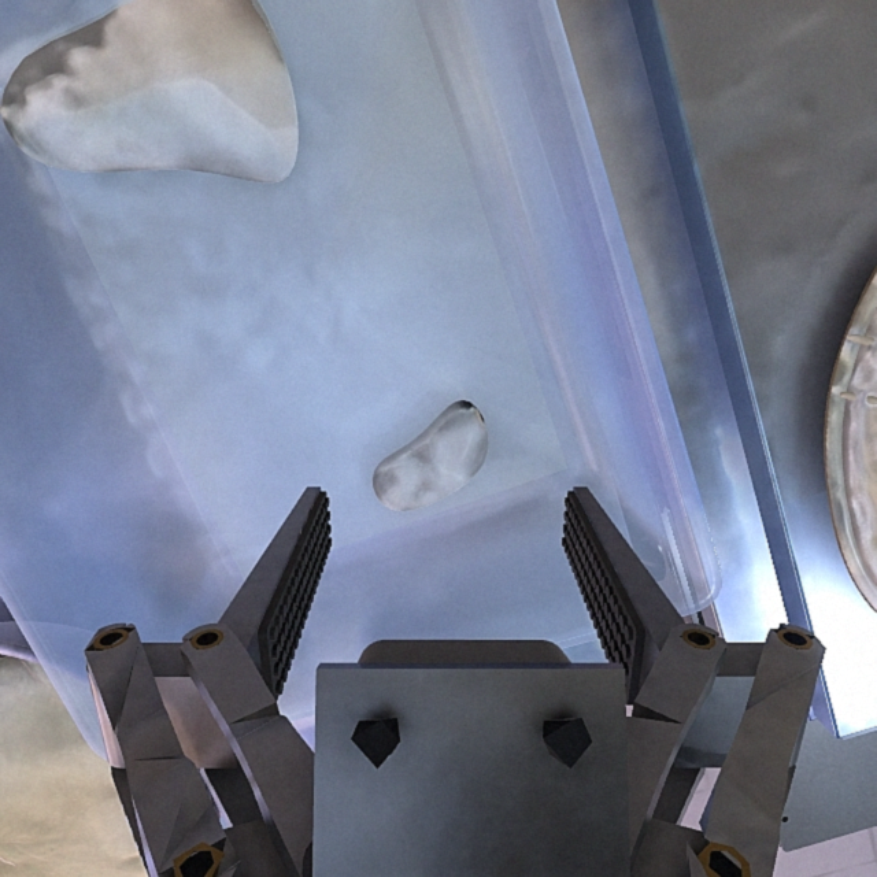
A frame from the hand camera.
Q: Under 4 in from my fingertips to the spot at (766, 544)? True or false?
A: False.
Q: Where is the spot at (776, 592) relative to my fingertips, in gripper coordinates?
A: Right by 7.4 in / down by 4.2 in / forward by 4.4 in.
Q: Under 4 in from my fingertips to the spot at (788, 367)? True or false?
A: False.
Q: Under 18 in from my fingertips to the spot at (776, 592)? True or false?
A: True.
